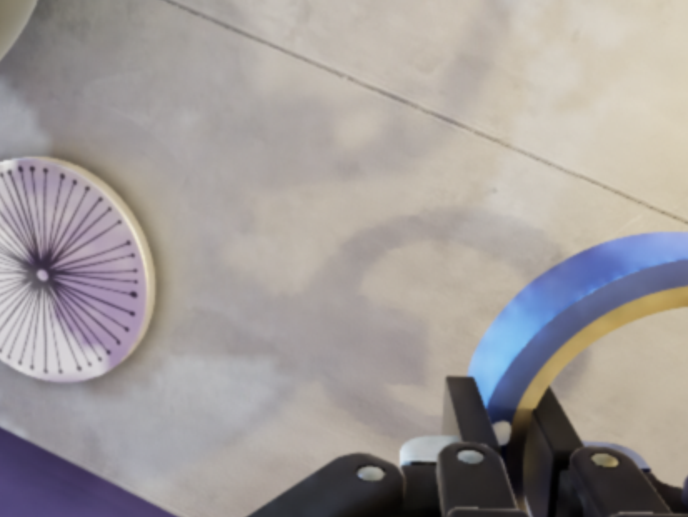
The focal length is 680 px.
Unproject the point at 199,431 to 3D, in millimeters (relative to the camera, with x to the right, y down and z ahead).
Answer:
(-67, 81, 319)

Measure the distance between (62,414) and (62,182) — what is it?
0.379 ft

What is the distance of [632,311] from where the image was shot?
13.8cm

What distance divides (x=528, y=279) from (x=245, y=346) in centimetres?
12.6

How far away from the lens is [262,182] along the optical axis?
285 mm

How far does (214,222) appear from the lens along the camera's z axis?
29.4 centimetres

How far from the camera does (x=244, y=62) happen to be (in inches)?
10.85

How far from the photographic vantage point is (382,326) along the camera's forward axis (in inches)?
11.20

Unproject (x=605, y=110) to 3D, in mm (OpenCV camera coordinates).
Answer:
(96, -54, 245)

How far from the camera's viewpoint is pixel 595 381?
26.7 cm

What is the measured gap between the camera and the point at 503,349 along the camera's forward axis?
5.88 inches

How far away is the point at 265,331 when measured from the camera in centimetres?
29.9

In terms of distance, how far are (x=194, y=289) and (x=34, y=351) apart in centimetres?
8.5

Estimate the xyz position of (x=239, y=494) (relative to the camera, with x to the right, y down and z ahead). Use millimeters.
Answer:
(-49, 111, 321)

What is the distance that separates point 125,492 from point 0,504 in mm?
61

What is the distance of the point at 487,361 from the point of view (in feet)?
0.509
